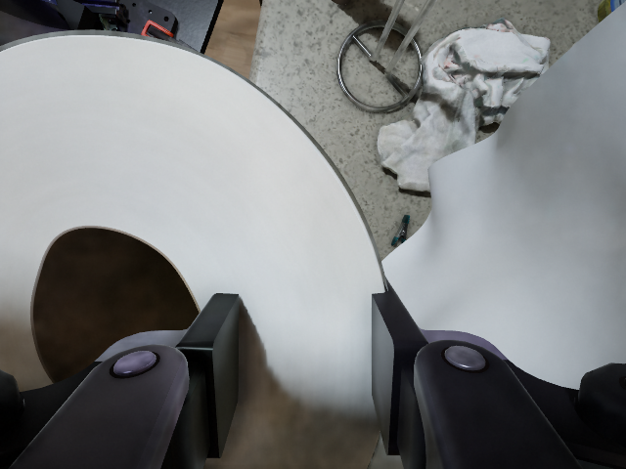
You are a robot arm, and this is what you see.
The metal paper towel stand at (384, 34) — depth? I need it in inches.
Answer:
about 16.0 inches
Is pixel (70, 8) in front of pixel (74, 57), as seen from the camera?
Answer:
no
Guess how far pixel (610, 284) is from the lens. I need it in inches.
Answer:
about 3.8 inches
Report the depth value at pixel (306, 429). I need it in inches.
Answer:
about 2.6 inches
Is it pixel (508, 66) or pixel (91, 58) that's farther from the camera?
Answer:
pixel (508, 66)
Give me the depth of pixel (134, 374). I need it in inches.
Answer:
about 1.5 inches
